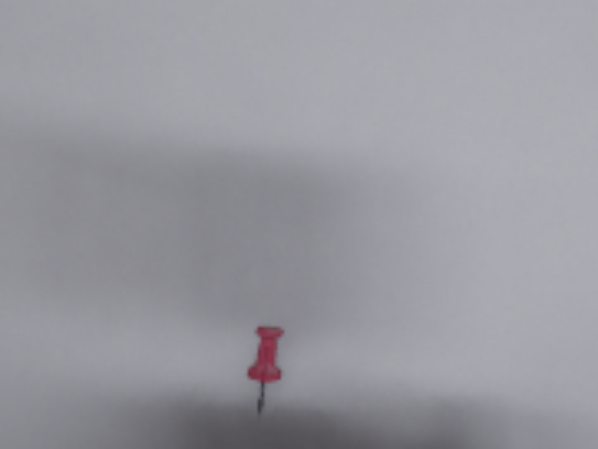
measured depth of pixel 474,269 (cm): 15.7
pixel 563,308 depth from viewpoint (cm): 15.2
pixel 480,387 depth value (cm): 15.9
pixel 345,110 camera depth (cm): 16.3
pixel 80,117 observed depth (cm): 18.1
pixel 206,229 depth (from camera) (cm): 17.5
